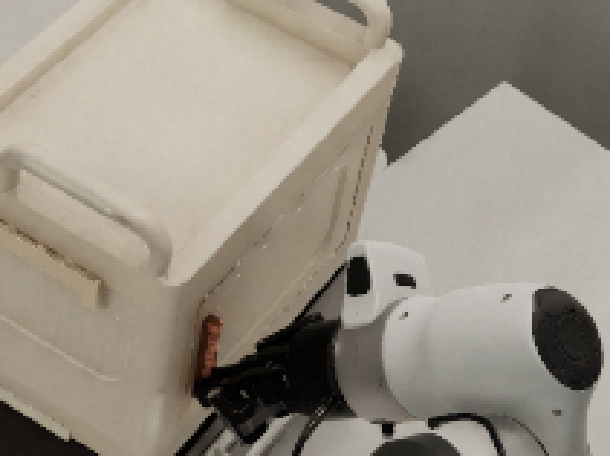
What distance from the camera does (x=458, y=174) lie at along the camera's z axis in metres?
2.097

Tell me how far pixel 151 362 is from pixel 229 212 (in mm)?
129

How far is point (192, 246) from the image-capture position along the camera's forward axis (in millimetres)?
1346

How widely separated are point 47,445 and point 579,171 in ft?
2.733

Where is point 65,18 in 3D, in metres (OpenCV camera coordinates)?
(-0.198, -0.173, 1.511)

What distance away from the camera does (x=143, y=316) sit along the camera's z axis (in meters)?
1.355

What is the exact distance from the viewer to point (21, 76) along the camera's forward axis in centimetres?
145.6

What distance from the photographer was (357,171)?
1585 mm

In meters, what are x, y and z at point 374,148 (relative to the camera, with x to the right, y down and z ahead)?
(0.060, -0.069, 1.593)

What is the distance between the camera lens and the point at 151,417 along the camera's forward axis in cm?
143.3

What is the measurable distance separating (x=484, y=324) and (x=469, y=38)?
134.4 cm

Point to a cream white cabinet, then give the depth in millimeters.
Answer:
(131, 278), 1333 millimeters

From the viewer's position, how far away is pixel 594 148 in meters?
2.161

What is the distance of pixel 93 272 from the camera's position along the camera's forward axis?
135.4 centimetres
